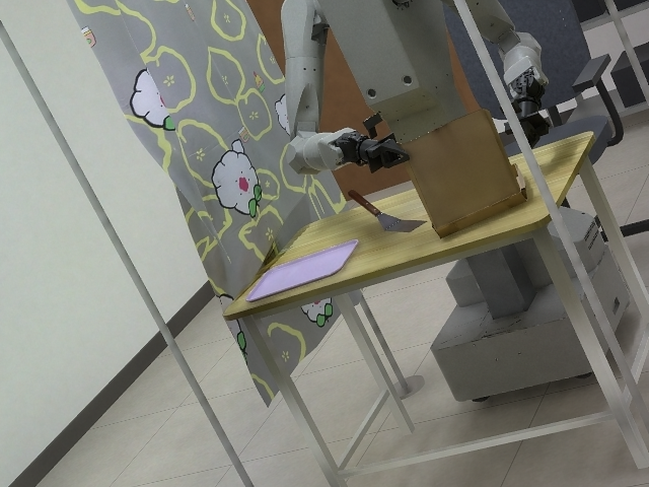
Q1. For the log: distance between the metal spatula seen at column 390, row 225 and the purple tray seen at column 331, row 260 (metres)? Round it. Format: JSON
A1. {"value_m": 0.2}

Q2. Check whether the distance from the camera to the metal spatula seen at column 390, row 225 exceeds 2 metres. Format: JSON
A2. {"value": true}

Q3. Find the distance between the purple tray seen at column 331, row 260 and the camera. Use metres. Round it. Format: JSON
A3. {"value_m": 3.9}

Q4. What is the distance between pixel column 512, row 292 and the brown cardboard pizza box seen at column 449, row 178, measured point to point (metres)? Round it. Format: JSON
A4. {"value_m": 0.8}

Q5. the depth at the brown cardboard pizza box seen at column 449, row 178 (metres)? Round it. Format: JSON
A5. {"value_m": 3.5}

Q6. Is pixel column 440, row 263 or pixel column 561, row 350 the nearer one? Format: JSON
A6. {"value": "pixel column 440, row 263"}

